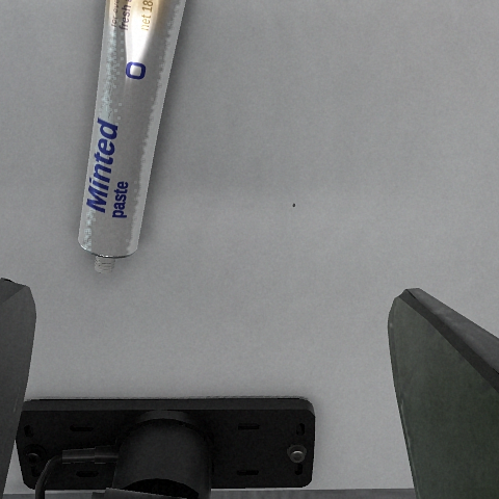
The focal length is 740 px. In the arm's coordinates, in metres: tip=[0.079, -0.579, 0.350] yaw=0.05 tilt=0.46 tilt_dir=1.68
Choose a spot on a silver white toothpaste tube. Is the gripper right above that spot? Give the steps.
Silver white toothpaste tube: at (129, 33)
Where the gripper would land: (225, 22)
Gap right in the picture ≈ -0.046 m
Gap up in the picture ≈ -0.003 m
Picture right, in the arm's axes = (cos(yaw), sin(yaw)) = (cos(0.05), sin(0.05)) = (0.999, 0.050)
Picture up, in the arm's axes = (-sin(yaw), cos(yaw)) = (-0.050, 0.999)
Move = gap right × picture right + gap up × picture up = -0.046 × (0.999, 0.050) + (-0.003) × (-0.050, 0.999) = (-0.046, -0.005) m
New position = tip + move = (0.079, -0.579) + (-0.046, -0.005) = (0.033, -0.584) m
Length of the move = √((-0.046)² + (-0.005)²) = 0.046 m
Lined up (within 0.02 m)? 0.046 ≥ 0.02, so no
